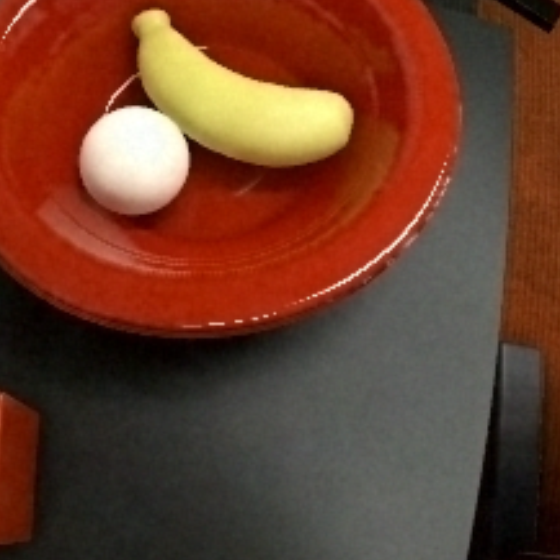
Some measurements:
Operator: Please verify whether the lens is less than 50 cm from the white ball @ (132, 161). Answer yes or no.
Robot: yes
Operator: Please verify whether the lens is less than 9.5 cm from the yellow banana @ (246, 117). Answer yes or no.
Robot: no
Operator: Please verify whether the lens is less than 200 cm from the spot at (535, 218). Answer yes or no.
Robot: yes
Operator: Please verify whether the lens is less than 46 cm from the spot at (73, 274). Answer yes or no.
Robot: yes
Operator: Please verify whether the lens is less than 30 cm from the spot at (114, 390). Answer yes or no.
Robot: yes
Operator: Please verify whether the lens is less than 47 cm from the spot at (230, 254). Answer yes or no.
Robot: yes
